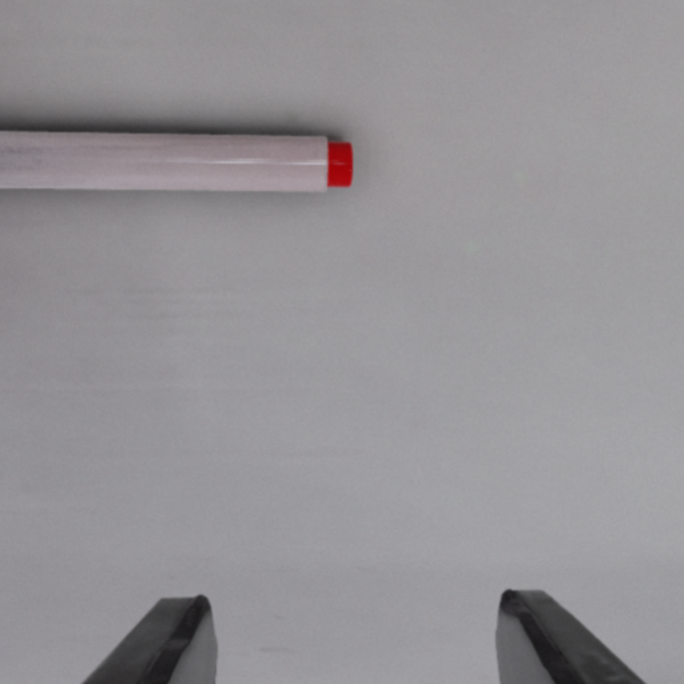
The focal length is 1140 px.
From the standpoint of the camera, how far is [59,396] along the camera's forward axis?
0.251 metres

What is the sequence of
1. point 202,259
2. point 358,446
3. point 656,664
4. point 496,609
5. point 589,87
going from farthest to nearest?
point 656,664 > point 496,609 > point 358,446 > point 202,259 > point 589,87

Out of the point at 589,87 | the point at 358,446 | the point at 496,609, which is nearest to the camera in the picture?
the point at 589,87

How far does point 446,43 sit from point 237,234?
0.055 metres

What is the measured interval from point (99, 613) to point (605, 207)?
0.182 metres

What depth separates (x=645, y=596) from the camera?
0.317 m

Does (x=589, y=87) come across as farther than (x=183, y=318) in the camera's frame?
No

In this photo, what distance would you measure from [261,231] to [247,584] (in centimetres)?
12.2

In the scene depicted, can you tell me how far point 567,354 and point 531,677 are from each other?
0.433 feet

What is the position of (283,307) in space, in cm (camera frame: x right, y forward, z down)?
(-1.2, 23.5, -0.7)

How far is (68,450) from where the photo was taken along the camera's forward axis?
265 millimetres

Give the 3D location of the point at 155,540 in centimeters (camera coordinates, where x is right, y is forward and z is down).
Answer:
(-4.8, 29.0, 5.1)

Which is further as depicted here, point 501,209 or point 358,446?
point 358,446

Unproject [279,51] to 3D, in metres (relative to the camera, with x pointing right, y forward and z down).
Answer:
(-0.010, 0.194, -0.049)

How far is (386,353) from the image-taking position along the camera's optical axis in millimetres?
245

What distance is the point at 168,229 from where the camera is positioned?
22.0cm

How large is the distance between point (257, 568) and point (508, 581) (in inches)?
2.72

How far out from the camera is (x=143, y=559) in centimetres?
29.6

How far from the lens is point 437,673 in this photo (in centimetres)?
34.4

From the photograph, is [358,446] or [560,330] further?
[358,446]

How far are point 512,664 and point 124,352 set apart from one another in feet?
0.430

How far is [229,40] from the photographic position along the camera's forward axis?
19.2 cm

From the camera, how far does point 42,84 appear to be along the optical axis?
0.197 metres
